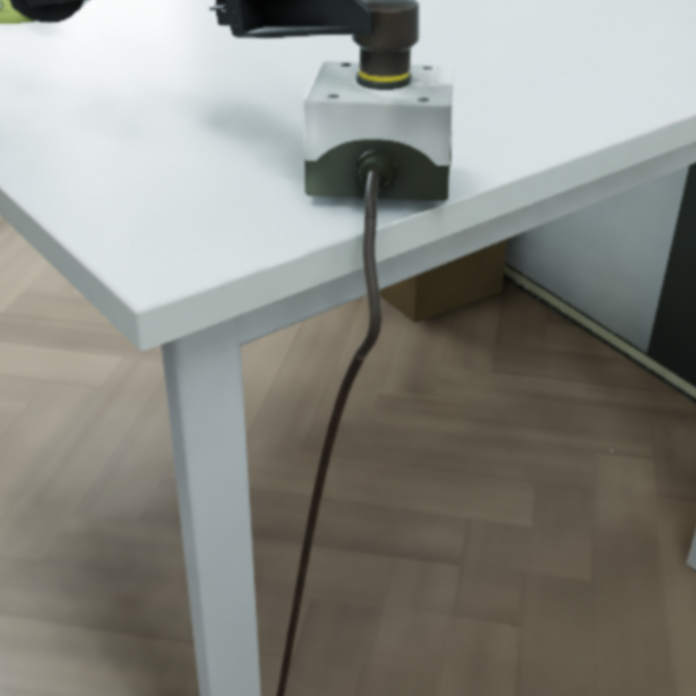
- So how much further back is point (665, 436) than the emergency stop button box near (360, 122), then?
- 0.99 metres
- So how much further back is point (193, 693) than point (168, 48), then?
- 0.34 metres
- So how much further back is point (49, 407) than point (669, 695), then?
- 0.43 metres
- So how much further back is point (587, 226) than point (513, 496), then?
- 0.28 metres
